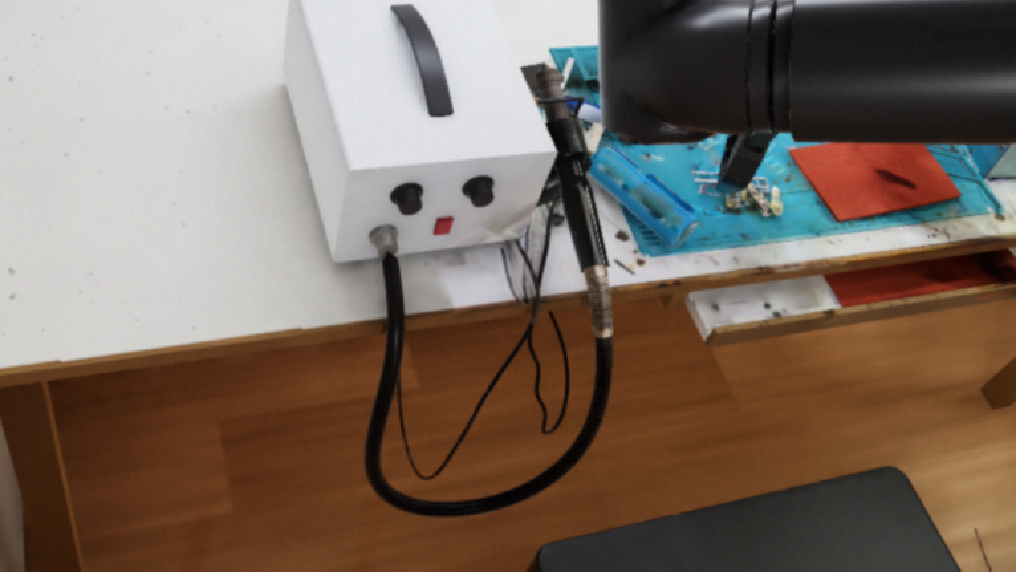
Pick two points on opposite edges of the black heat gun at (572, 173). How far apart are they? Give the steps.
True span ≈ 16.2 cm
Edge pixels: (559, 102), (593, 277)
Span in the image = √((593 - 559)² + (277 - 102)²) = 178 px
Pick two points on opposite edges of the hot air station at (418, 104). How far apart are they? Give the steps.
True span ≈ 22.8 cm
Edge pixels: (295, 121), (528, 89)
Span in the image = √((528 - 295)² + (121 - 89)²) = 235 px
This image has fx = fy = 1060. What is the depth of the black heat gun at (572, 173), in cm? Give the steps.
Distance = focal length × true span / span in the image = 1060 × 16.2 / 178 = 96.5 cm
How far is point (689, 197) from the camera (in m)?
1.111
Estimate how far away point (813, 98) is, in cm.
55.4
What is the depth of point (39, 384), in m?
1.028
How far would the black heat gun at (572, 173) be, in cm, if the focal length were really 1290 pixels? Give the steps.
Distance = focal length × true span / span in the image = 1290 × 16.2 / 178 = 117.4 cm
